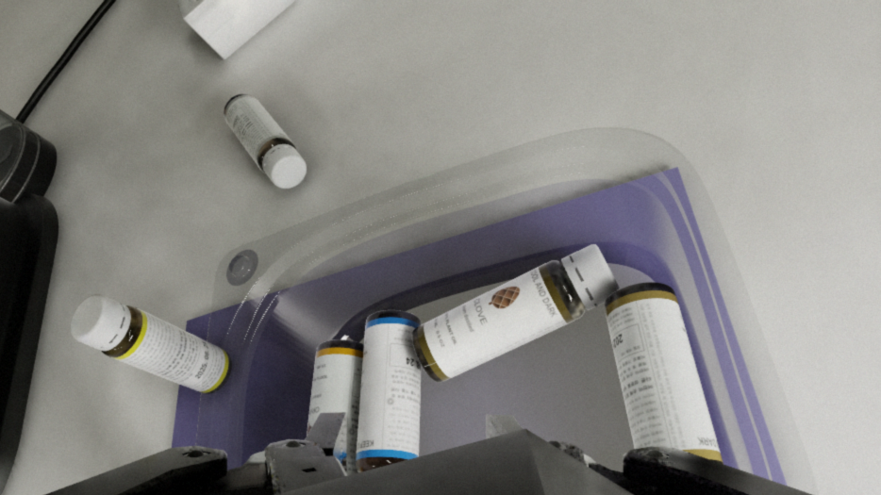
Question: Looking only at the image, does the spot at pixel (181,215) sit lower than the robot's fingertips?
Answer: no

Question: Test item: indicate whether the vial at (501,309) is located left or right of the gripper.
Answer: right

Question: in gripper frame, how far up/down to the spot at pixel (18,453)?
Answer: 0.059 m down

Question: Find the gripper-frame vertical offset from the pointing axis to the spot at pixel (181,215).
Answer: 0.085 m up

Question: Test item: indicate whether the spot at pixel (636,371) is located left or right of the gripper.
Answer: right

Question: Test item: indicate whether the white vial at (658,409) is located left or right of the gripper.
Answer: right

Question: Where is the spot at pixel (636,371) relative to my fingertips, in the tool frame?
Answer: 0.070 m right / 0.018 m up / 0.026 m forward

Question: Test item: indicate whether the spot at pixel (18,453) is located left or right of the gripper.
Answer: left

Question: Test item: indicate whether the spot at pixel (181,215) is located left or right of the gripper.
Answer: left

